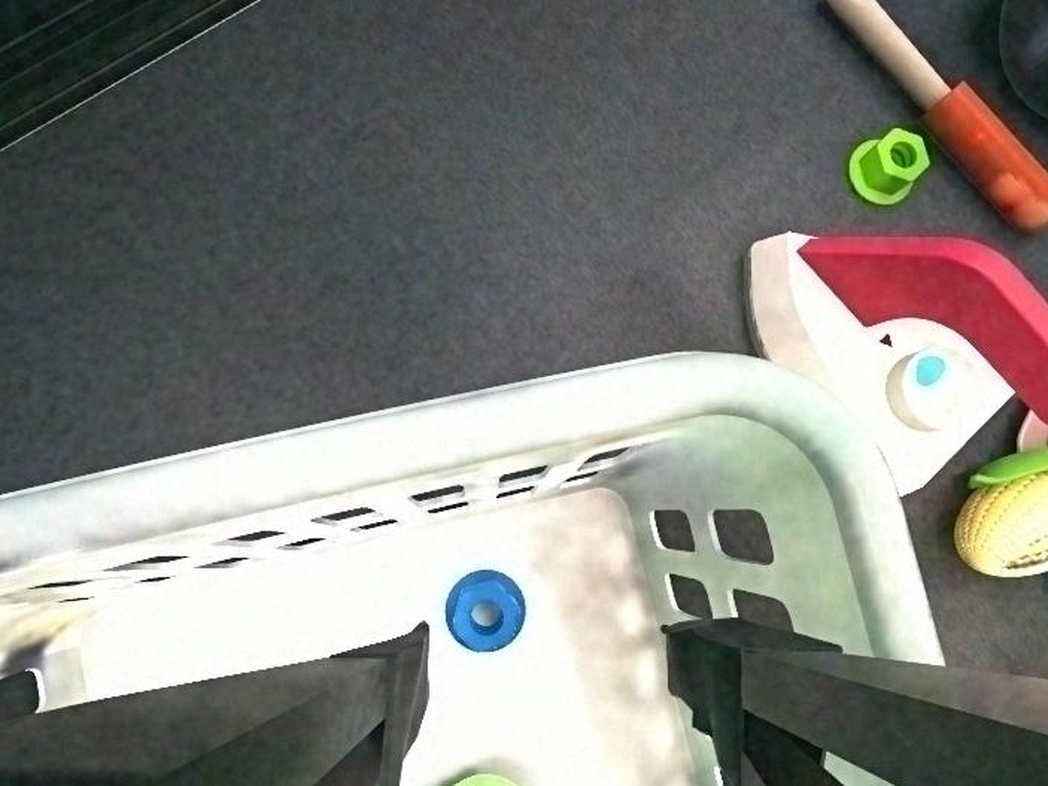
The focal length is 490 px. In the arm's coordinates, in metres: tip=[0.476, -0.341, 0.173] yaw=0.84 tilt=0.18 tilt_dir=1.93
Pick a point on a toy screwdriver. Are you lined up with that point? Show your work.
Toy screwdriver: at (944, 115)
Spot straight below the gripper: (509, 570)
Offset right in the image ~ 0.204 m
Offset up in the image ~ 0.208 m
Image right, in the arm's axes = (cos(yaw), sin(yaw)) = (cos(0.84), sin(0.84)) = (0.667, 0.745)
Image up, in the arm's axes = (-sin(yaw), cos(yaw)) = (-0.745, 0.667)
Move = offset right * image right + offset up * image up = 0.204 * (0.667, 0.745) + 0.208 * (-0.745, 0.667) = (-0.019, 0.291) m
Target = tip + move = (0.476, -0.341) + (-0.019, 0.291) = (0.457, -0.050) m
Length of the move = sqrt((-0.019)**2 + 0.291**2) = 0.292 m
Lined up (within 0.02 m)? 0.292 >= 0.02, so no
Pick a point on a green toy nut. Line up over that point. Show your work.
Green toy nut: at (887, 170)
Spot straight below the gripper: (509, 570)
Offset right in the image ~ 0.173 m
Offset up in the image ~ 0.180 m
Image right, in the arm's axes = (cos(yaw), sin(yaw)) = (cos(0.84), sin(0.84)) = (0.667, 0.745)
Image up, in the arm's axes = (-sin(yaw), cos(yaw)) = (-0.745, 0.667)
Move = offset right * image right + offset up * image up = 0.173 * (0.667, 0.745) + 0.180 * (-0.745, 0.667) = (-0.019, 0.249) m
Target = tip + move = (0.476, -0.341) + (-0.019, 0.249) = (0.457, -0.092) m
Length of the move = sqrt((-0.019)**2 + 0.249**2) = 0.250 m
Lined up to begin with (within 0.02 m)? 0.250 >= 0.02, so no
